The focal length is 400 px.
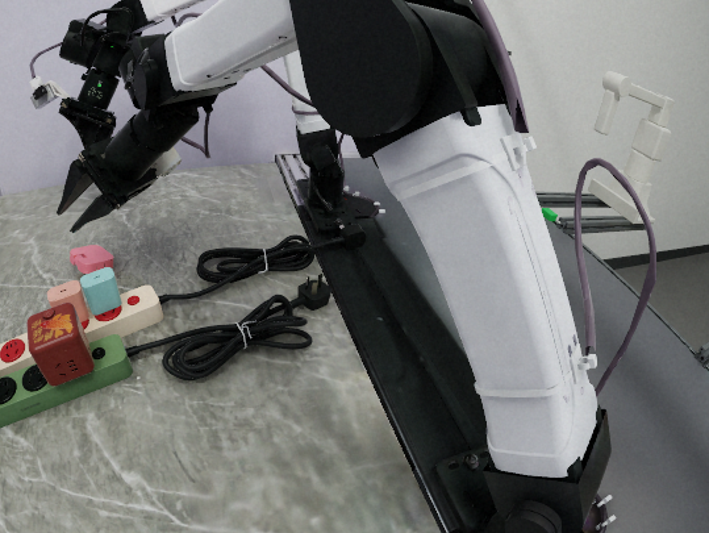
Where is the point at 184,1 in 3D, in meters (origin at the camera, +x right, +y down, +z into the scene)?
(-0.248, -0.388, 0.468)

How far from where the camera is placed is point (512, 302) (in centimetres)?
17.4

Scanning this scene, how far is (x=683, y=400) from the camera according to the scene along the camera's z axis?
419 mm

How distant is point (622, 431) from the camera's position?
0.381 m

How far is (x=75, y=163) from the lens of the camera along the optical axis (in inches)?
14.26

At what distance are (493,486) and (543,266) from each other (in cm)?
14.3

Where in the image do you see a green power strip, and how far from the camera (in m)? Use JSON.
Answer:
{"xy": [24, 388], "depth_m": 0.311}

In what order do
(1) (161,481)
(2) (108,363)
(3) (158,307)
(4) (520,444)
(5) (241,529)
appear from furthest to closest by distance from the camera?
(3) (158,307)
(2) (108,363)
(1) (161,481)
(5) (241,529)
(4) (520,444)

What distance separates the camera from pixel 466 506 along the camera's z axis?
0.297 meters

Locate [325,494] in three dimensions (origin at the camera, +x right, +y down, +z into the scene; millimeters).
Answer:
(-26, 201, 317)

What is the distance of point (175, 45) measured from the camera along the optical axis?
0.267 metres

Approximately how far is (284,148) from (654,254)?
0.866 m

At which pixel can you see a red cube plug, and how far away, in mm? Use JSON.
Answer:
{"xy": [55, 334], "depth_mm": 305}

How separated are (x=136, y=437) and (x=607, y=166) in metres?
0.488

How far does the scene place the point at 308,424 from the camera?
37.6 cm

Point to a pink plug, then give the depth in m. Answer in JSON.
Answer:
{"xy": [96, 258], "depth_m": 0.508}

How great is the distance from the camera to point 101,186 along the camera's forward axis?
37.2 cm

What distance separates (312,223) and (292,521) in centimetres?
49.3

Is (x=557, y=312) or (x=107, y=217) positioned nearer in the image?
(x=557, y=312)

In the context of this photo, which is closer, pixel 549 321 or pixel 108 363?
pixel 549 321

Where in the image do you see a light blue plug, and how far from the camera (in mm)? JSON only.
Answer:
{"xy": [95, 286], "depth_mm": 392}
